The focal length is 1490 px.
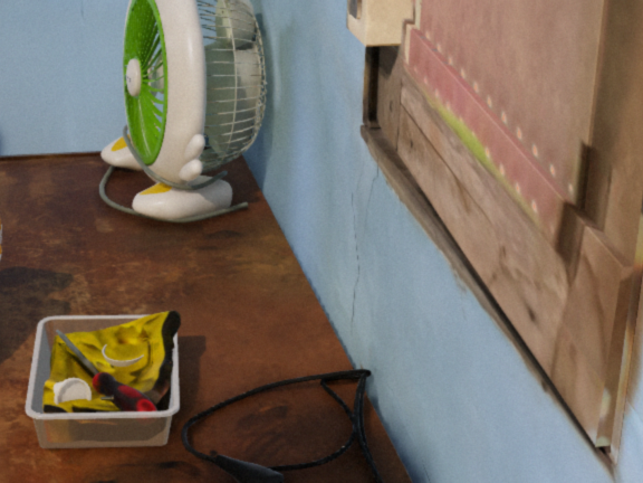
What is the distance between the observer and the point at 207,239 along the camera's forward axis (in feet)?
4.99

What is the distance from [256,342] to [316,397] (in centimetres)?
10.8

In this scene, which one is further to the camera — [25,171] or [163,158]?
[25,171]

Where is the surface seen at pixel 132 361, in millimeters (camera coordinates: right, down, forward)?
(-157, 100, 1237)

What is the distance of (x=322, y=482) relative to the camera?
111.9cm

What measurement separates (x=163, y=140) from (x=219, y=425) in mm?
425

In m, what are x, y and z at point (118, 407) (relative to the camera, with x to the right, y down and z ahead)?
(-0.158, 0.129, 1.161)

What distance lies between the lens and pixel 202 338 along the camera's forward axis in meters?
1.32

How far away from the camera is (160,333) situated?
4.091 ft

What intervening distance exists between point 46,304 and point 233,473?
353mm

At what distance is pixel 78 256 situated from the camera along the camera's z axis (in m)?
1.47

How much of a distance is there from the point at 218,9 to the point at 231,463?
647 mm

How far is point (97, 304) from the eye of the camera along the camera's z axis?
137.6cm

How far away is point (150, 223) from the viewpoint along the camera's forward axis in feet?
5.09

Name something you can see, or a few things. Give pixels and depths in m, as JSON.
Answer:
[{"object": "black power cord", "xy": [251, 473], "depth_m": 1.085}, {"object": "grey cord", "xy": [220, 212], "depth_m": 1.573}, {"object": "translucent plastic tray", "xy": [86, 423], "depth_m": 1.134}]

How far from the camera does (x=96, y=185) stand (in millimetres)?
1643

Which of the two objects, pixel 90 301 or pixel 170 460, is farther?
pixel 90 301

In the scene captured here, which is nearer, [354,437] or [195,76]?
[354,437]
